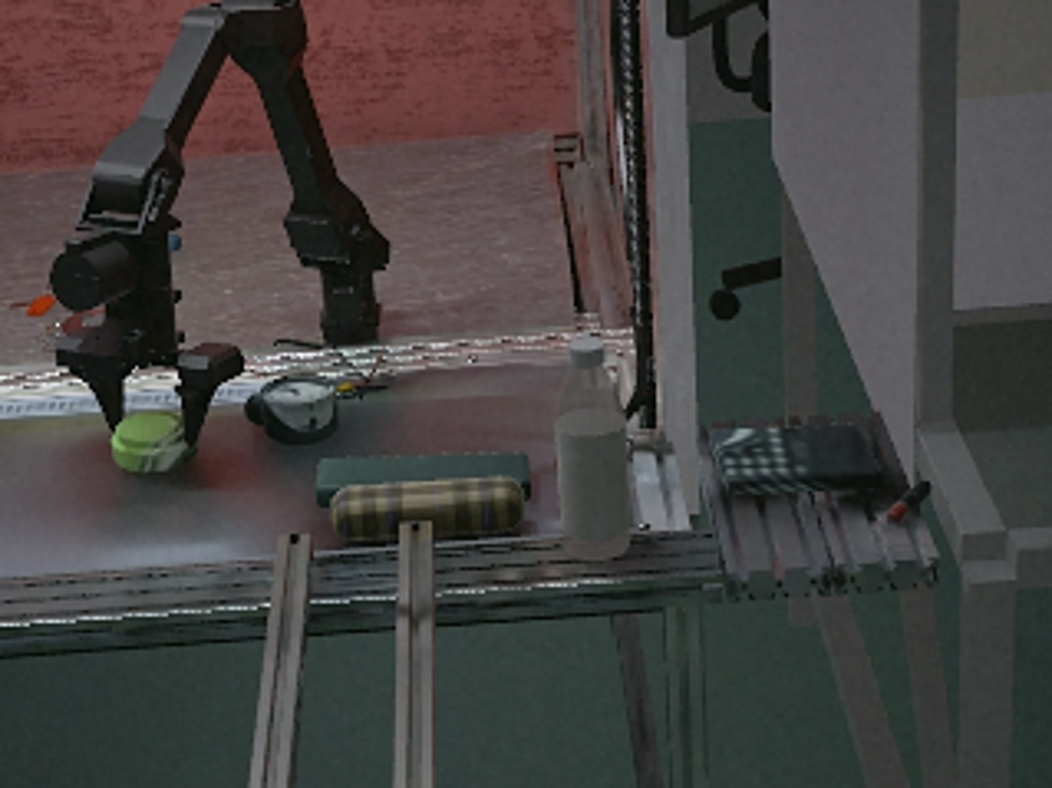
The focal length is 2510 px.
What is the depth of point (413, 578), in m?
2.15
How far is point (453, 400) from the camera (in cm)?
253.4
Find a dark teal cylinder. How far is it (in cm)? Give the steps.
Position in the image: (305, 397)
Endpoints: (244, 408), (339, 408)
Apparent size = 339 - 244 = 95 px
Real size ≈ 9.8 cm
Depth = focal length * real size / apparent size = 2510 * 9.8 / 95 = 258.9 cm
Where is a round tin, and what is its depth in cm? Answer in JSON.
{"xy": [136, 453], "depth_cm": 240.8}
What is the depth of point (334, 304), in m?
2.68
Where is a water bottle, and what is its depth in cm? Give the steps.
Position in the image: (605, 515)
Endpoints: (584, 336), (596, 560)
Apparent size = sqrt((596 - 584)^2 + (560 - 336)^2) = 224 px
Real size ≈ 19.8 cm
Depth = focal length * real size / apparent size = 2510 * 19.8 / 224 = 221.9 cm
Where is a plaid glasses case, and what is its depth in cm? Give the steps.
Position in the image: (469, 509)
Endpoints: (330, 514), (524, 502)
Apparent size = sqrt((524 - 330)^2 + (514 - 502)^2) = 194 px
Real size ≈ 17.4 cm
Depth = focal length * real size / apparent size = 2510 * 17.4 / 194 = 225.1 cm
